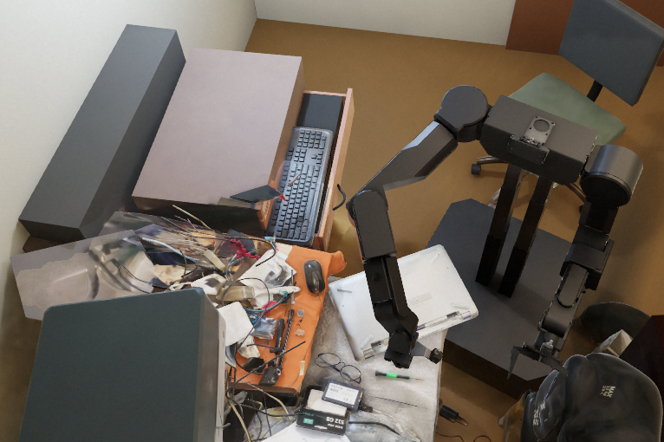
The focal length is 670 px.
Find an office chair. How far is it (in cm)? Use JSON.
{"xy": [602, 54], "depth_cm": 266.1}
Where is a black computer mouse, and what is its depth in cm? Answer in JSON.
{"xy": [314, 286], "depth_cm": 185.8}
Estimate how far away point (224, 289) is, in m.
1.817
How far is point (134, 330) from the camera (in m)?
1.485
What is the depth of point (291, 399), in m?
1.790
